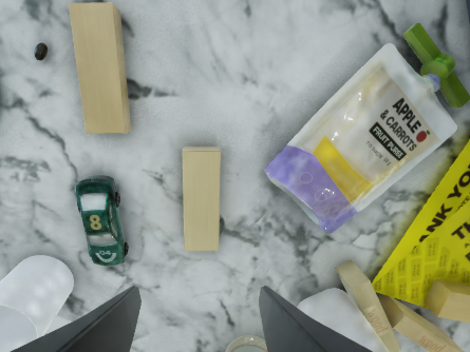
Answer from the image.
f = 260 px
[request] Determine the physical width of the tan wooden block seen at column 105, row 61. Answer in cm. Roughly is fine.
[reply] 3 centimetres
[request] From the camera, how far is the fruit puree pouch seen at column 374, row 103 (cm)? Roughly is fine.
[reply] 16 centimetres
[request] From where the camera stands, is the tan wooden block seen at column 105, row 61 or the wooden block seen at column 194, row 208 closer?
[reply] the tan wooden block
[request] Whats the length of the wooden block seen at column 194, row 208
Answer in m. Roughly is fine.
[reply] 0.08 metres
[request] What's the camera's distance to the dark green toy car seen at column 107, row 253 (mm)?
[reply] 192 millimetres
